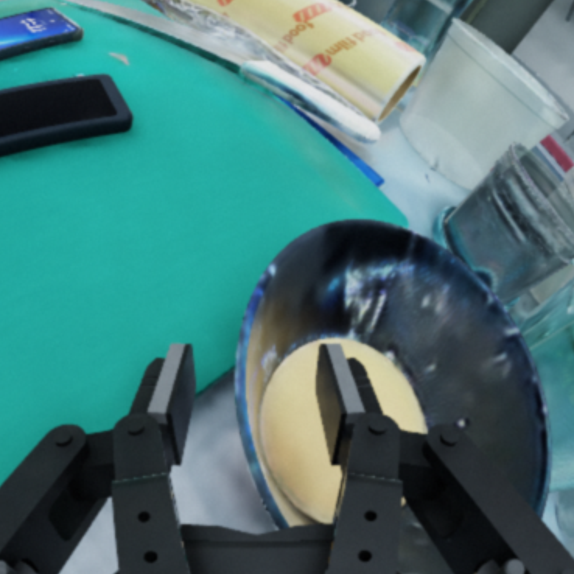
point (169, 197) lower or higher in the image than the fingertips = higher
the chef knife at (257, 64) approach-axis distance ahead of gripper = 26.2 cm
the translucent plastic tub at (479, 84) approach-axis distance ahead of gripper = 26.6 cm
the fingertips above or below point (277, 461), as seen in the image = above
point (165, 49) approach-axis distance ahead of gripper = 27.4 cm
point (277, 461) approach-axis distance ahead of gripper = 1.1 cm
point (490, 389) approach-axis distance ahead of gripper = 3.8 cm
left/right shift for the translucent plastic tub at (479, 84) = 22.6 cm right
